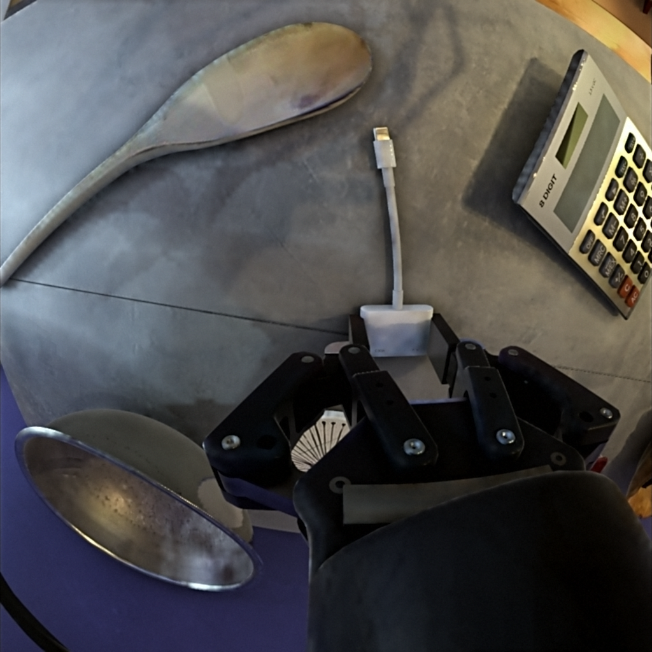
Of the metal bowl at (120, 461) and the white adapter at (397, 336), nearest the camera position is the metal bowl.
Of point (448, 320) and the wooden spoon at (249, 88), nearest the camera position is the wooden spoon at (249, 88).
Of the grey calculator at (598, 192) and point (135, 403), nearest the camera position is the grey calculator at (598, 192).
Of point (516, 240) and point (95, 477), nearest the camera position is point (516, 240).
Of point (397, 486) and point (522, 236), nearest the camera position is point (397, 486).
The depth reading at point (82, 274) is 0.159 m.
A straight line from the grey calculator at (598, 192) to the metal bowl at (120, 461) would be 0.275 m long.
